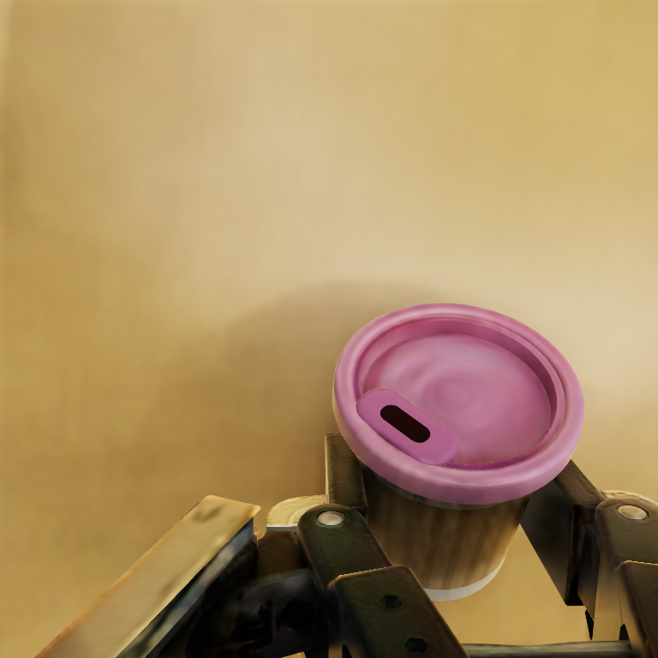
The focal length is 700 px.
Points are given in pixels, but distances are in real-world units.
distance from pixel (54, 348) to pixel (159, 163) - 5.6 cm
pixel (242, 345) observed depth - 18.9 cm
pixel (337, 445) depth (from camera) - 15.7 cm
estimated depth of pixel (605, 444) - 19.6 cm
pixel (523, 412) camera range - 14.3 cm
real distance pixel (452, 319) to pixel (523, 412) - 2.7 cm
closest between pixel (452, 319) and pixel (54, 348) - pixel (452, 319)
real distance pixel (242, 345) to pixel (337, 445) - 4.6 cm
